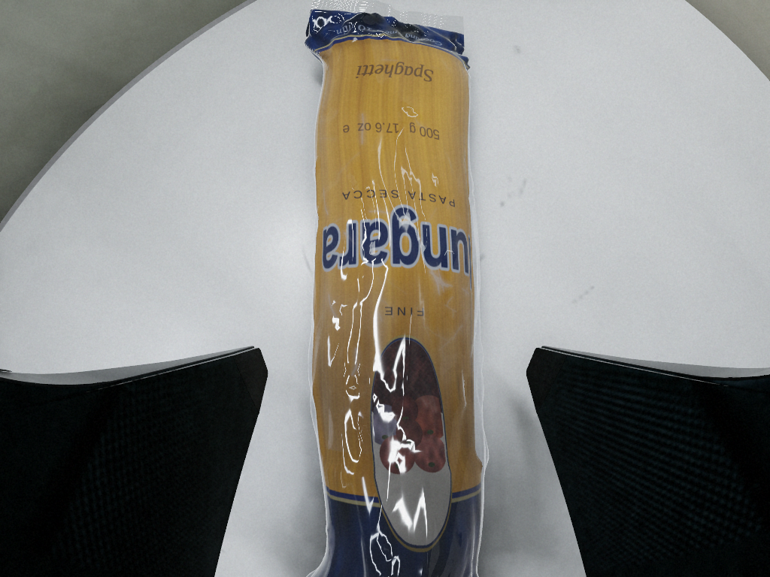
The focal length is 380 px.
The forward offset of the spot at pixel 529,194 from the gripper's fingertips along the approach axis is 8.2 cm.
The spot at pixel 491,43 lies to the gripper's right.
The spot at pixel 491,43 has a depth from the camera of 18.3 cm.
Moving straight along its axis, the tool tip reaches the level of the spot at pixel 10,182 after 13.1 cm.
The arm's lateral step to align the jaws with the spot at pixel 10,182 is 30.1 cm to the left.
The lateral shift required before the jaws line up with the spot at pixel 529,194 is 6.2 cm to the right.
